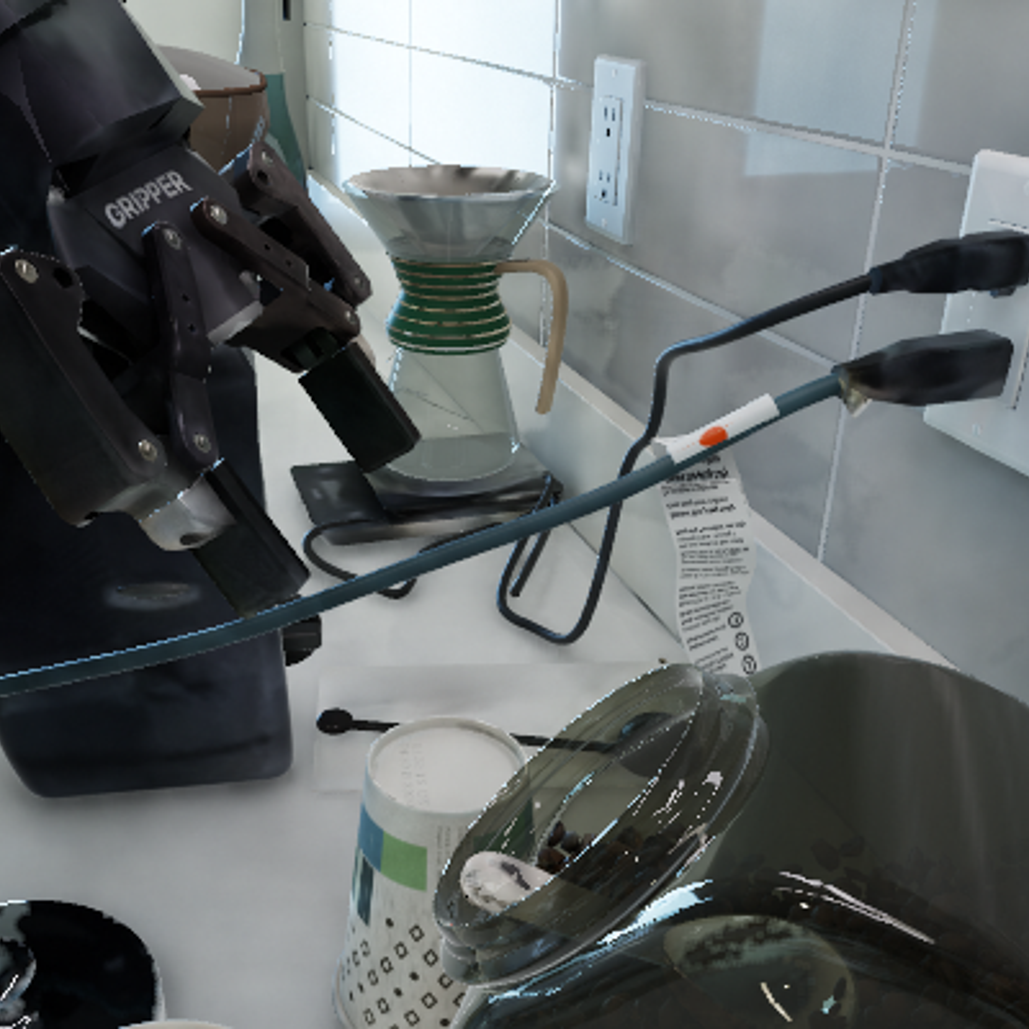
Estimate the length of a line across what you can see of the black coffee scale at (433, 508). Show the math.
True size ≈ 18.1 cm
Edges: (306, 506), (547, 483)
Size in the image = √((547 - 306)² + (506 - 483)²) = 242 px
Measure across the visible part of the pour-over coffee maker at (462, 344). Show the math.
True size ≈ 24.2 cm
Edges: (449, 165), (473, 478)
Size in the image = √((473 - 449)² + (478 - 165)²) = 314 px
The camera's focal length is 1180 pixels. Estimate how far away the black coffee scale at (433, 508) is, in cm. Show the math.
Distance from the camera = focal length × true size / size in the image = 1180 × 18.1 / 242 = 88.3 cm
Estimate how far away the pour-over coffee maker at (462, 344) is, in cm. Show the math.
Distance from the camera = focal length × true size / size in the image = 1180 × 24.2 / 314 = 90.9 cm
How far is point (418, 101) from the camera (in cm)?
122.3
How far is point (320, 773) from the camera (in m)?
0.612
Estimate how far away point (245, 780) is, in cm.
60.5
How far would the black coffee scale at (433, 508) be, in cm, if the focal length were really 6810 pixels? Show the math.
Distance from the camera = focal length × true size / size in the image = 6810 × 18.1 / 242 = 509.3 cm
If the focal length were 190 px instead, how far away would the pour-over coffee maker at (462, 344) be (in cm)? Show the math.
Distance from the camera = focal length × true size / size in the image = 190 × 24.2 / 314 = 14.6 cm
